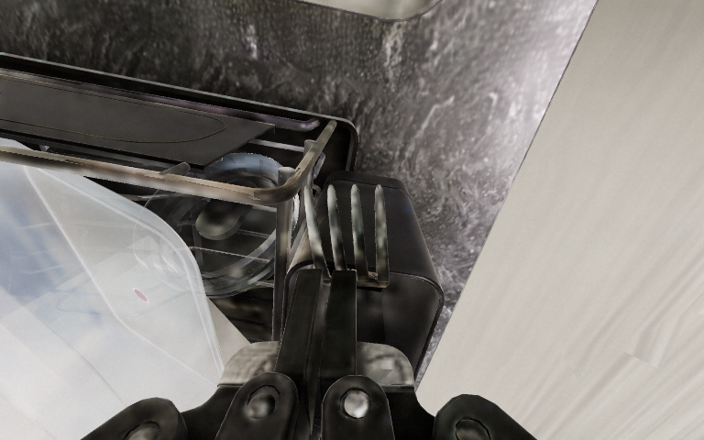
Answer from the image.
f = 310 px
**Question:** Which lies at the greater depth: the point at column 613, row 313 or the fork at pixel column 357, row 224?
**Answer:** The point at column 613, row 313.

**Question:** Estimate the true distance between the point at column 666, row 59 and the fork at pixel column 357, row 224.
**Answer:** 1.321 m.

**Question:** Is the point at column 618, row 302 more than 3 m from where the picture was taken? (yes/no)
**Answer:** No.

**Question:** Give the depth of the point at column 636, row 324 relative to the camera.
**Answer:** 1.370 m.

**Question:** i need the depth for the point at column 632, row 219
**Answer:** 1.150 m.

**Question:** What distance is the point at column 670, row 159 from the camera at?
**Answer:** 1.043 m.

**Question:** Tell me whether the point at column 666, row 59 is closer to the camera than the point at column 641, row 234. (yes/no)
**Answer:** Yes.

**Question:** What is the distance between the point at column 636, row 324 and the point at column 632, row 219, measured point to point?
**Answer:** 0.554 m.

